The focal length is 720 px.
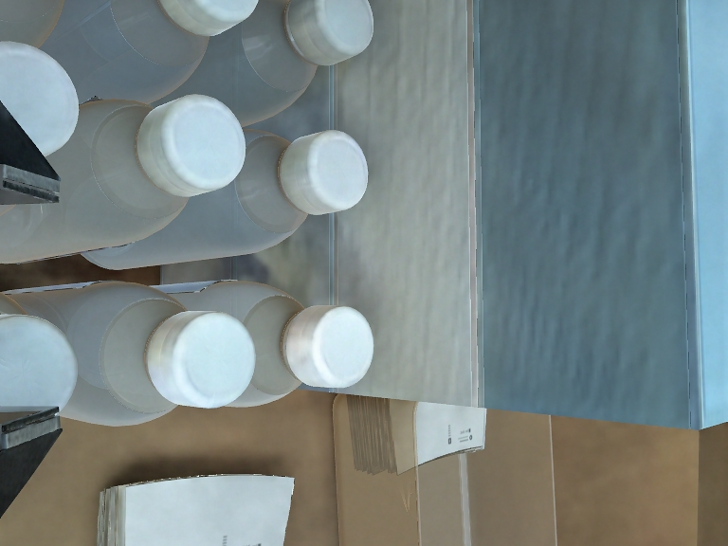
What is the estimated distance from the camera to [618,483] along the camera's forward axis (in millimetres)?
851

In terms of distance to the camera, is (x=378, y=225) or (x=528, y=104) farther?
(x=378, y=225)

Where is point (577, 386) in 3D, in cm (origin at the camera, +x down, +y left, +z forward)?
(3.8, -7.2, 24.1)

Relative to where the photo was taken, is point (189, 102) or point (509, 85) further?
point (509, 85)

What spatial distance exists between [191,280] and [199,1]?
0.210 metres

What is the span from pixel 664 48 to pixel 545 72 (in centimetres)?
4.3

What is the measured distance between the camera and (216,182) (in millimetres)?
237

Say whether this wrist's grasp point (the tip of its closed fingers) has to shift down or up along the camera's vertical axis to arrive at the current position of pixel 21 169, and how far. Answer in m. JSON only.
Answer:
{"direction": "up", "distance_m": 0.028}

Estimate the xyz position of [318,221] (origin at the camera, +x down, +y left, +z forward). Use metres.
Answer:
(-0.024, 0.021, 0.340)

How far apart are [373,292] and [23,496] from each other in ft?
0.748

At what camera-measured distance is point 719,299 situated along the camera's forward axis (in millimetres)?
228

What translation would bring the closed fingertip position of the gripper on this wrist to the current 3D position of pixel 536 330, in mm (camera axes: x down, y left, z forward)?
(13, -141, 95)

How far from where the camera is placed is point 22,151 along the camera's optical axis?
14.3 centimetres

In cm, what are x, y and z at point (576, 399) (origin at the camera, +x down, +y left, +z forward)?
(4.3, -7.2, 24.1)

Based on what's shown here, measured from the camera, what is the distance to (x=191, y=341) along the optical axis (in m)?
0.228

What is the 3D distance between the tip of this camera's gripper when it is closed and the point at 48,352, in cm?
4.2

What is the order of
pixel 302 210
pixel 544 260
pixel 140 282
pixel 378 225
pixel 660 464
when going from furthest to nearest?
pixel 660 464, pixel 140 282, pixel 378 225, pixel 302 210, pixel 544 260

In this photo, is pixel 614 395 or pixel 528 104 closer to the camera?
pixel 614 395

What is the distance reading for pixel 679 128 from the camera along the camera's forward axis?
0.723 ft

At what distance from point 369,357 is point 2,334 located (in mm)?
136

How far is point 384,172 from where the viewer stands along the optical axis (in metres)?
0.310

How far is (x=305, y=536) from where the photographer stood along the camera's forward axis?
1.694ft

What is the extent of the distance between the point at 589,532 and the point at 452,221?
2.092ft

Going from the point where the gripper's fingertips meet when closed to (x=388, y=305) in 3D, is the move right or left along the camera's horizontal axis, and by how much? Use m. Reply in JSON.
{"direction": "right", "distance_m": 0.091}

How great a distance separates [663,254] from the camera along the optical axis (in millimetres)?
222

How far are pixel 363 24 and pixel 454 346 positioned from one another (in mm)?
135

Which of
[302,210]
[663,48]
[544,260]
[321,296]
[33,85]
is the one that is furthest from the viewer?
[321,296]
